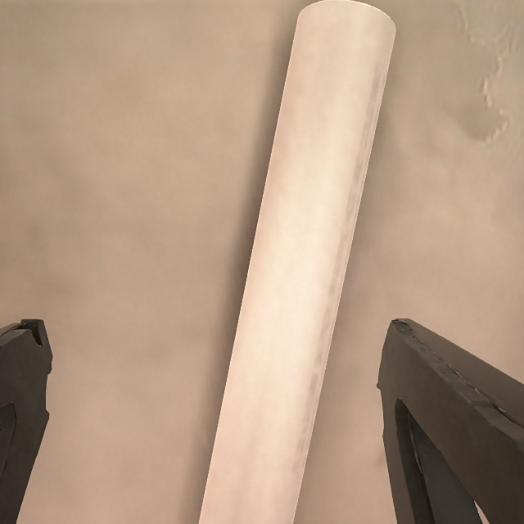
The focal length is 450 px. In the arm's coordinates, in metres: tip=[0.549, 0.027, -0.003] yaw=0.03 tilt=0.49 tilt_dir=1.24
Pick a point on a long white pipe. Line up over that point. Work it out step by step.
Long white pipe: pixel (265, 357)
Going straight down, the gripper lands at: (194, 284)
Offset right in the image ≈ 0.020 m
Offset up in the image ≈ -0.019 m
Image right, in the arm's axes = (cos(yaw), sin(yaw)) = (cos(0.03), sin(0.03)) = (1.000, 0.030)
Image up, in the arm's axes = (-sin(yaw), cos(yaw)) = (-0.030, 1.000)
Move = offset right × image right + offset up × image up = 0.020 × (1.000, 0.030) + (-0.019) × (-0.030, 1.000) = (0.021, -0.018) m
Target = tip + move = (0.549, 0.027) + (0.021, -0.018) = (0.570, 0.009) m
Distance to move = √(0.021² + (-0.018)²) = 0.028 m
Lined up already (within 0.02 m)? 0.028 ≥ 0.02, so no
